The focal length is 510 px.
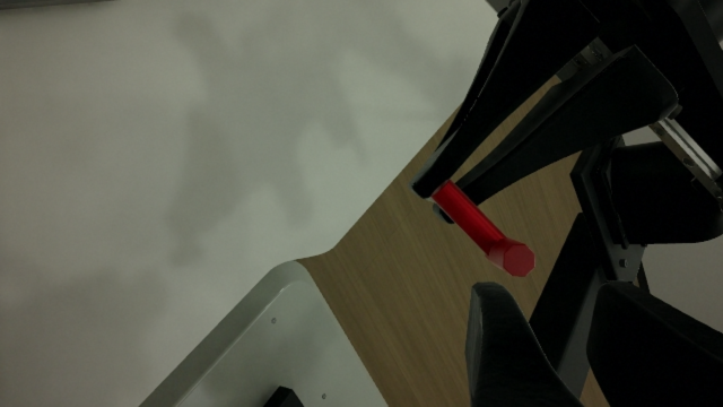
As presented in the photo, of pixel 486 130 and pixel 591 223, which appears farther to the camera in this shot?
pixel 591 223

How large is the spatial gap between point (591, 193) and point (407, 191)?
1181 millimetres

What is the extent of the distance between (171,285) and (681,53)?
256 mm

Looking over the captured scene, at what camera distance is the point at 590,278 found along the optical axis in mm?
514

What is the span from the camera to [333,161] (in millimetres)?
382

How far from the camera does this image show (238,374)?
68.8 cm

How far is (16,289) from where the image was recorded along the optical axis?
0.23 m

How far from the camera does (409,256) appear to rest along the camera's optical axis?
165.0 cm

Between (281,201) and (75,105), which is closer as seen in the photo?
(75,105)

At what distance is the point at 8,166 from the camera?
230 mm

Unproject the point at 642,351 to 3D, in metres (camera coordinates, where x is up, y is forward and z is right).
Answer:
(-0.029, 0.100, 0.055)

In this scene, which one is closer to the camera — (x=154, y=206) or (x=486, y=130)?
(x=486, y=130)

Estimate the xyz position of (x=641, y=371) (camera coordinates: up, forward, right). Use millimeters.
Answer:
(-33, 101, 55)

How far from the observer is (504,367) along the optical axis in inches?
3.11

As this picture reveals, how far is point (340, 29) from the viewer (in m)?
0.40

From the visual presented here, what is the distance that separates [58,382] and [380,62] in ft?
1.05

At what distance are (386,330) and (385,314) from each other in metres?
0.05

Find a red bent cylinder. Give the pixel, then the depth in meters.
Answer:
(501, 245), 0.150 meters
